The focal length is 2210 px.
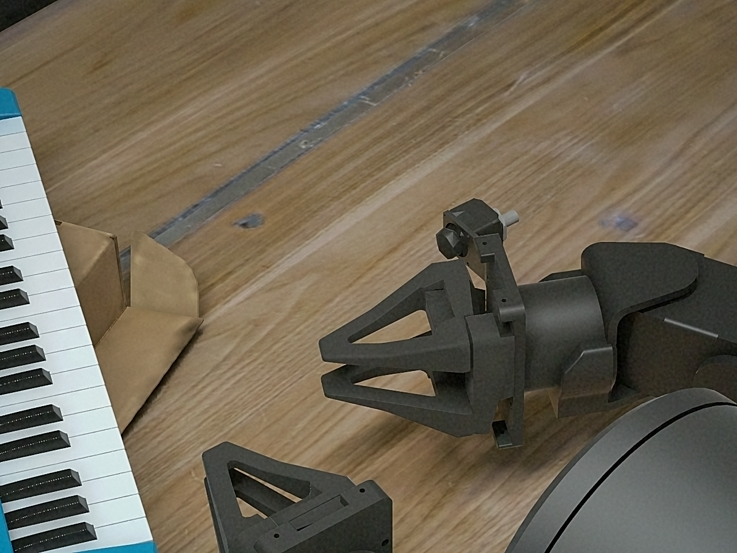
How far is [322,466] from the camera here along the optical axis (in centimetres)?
123.9

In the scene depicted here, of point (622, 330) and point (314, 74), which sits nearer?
point (622, 330)

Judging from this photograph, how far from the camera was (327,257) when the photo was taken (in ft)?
4.524

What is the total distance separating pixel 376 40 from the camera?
1559 millimetres

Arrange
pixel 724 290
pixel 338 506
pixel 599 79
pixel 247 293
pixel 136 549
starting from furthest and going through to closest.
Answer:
pixel 599 79 > pixel 247 293 > pixel 724 290 > pixel 136 549 > pixel 338 506

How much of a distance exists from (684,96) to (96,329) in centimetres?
44.2

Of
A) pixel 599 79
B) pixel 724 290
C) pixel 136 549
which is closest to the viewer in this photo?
pixel 136 549

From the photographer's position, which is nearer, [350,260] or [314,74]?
[350,260]

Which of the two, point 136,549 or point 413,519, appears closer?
point 136,549

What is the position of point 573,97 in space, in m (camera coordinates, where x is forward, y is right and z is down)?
(1.496, 0.139, -0.121)

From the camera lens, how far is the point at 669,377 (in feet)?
3.814

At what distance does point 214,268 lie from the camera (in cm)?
137.5

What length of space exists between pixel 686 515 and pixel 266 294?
79.1 centimetres

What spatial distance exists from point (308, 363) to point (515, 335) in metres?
0.213

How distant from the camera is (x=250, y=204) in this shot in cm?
142.3

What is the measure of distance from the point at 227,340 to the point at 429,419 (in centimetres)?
20.4

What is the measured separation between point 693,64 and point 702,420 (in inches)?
37.02

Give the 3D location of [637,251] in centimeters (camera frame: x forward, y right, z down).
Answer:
(116.6, 14.2, -1.3)

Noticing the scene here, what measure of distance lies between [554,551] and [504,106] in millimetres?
925

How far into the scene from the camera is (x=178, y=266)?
1.329 m

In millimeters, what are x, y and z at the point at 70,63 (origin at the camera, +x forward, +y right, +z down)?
(1555, -210, -150)

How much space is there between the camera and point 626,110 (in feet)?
4.863

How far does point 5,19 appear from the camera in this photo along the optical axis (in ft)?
5.379
